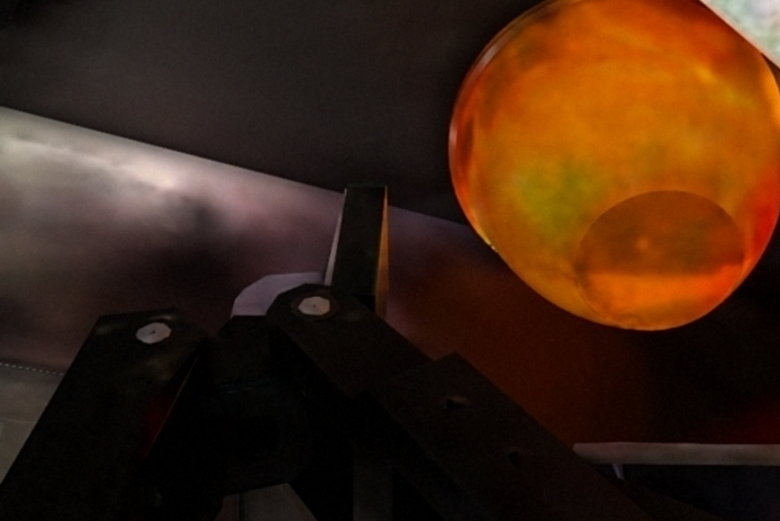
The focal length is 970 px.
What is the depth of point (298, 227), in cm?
21.2
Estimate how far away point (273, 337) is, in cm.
11.5
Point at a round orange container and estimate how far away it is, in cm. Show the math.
Pixel: (637, 82)
Edges: (488, 44), (760, 257)
Size in the image = sqrt((760 - 488)^2 + (257 - 44)^2) = 345 px
Real size ≈ 7.0 cm
Depth = focal length * real size / size in the image = 970 * 7.0 / 345 = 19.7 cm
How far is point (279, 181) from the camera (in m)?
0.224
